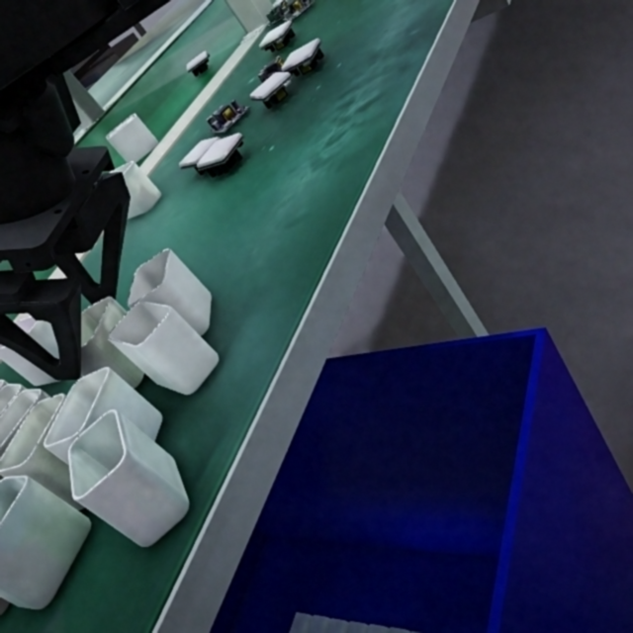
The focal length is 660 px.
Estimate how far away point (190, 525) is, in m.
0.282
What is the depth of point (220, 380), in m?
0.350
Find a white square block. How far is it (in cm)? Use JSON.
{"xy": [219, 153], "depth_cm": 56.6}
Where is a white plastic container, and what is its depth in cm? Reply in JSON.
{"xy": [138, 333], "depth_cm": 37.5}
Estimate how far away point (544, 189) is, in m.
1.649
